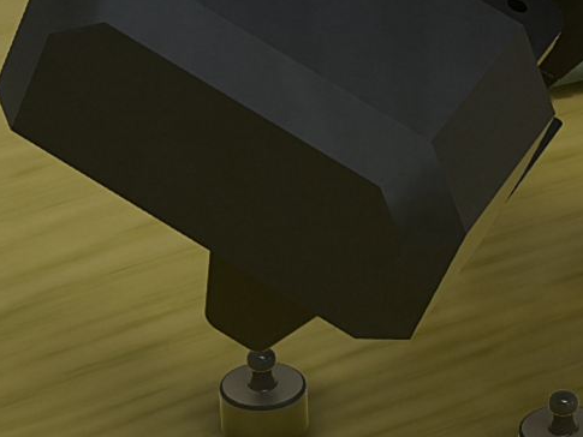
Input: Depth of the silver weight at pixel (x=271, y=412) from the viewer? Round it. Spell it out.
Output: Fifty centimetres.
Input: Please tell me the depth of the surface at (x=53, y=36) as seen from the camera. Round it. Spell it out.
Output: Thirty-seven centimetres.
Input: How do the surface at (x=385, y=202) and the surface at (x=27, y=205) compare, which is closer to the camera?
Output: The surface at (x=385, y=202).
